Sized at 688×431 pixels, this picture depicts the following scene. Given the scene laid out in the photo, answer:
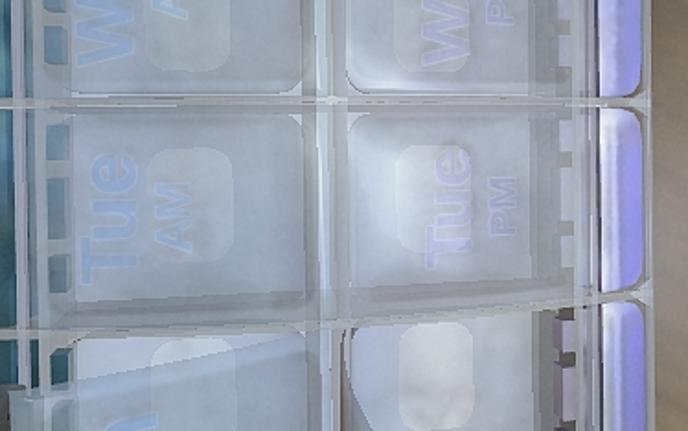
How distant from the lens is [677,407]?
148 mm

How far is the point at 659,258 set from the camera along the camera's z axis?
145mm

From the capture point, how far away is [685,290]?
146 mm

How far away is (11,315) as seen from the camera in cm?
11.1
